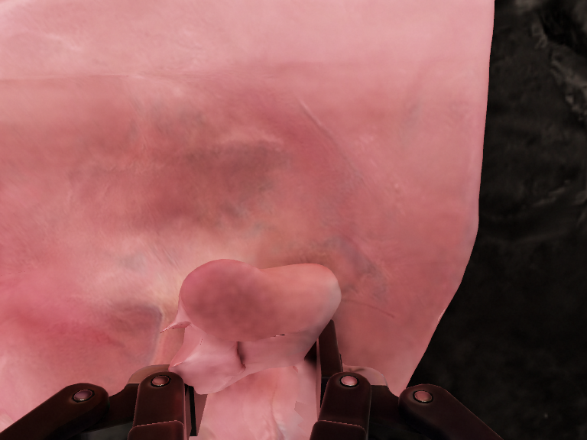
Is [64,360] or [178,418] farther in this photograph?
[64,360]

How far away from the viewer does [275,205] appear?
162 mm

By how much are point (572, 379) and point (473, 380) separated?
0.046m

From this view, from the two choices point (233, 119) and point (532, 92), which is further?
point (532, 92)

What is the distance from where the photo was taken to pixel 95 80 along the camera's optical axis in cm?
15.7

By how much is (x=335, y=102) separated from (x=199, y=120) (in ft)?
0.164

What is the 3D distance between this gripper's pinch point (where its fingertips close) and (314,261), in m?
0.038

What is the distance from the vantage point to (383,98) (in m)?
0.173

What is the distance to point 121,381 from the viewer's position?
18.0 cm

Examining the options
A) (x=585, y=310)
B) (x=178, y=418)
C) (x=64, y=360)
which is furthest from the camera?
(x=585, y=310)

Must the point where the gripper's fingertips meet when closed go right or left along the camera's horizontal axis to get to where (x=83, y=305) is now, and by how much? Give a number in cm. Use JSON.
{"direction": "left", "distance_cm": 7.0}

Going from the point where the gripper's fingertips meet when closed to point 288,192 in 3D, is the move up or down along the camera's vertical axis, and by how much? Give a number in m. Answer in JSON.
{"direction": "up", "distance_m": 0.053}

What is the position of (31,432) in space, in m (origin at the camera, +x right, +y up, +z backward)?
(-0.059, -0.048, -0.108)

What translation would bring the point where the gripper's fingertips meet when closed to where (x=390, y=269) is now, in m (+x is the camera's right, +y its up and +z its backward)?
(0.046, 0.026, -0.002)

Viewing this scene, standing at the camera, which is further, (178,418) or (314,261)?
(314,261)

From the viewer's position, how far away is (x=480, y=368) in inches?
8.78

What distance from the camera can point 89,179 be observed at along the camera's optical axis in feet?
0.589

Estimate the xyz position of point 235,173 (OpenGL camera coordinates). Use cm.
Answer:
(-1.9, 1.6, -16.2)

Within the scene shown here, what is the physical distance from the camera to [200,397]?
0.486 ft

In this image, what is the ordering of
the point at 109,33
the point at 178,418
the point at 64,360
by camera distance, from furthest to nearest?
1. the point at 64,360
2. the point at 109,33
3. the point at 178,418

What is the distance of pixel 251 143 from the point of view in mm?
162

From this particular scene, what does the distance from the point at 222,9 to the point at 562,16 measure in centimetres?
13.0

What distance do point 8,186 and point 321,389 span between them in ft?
0.430

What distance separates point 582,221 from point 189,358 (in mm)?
174

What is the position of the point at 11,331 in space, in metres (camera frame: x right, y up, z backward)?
(-0.099, -0.039, -0.169)

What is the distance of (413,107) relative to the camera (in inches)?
6.79
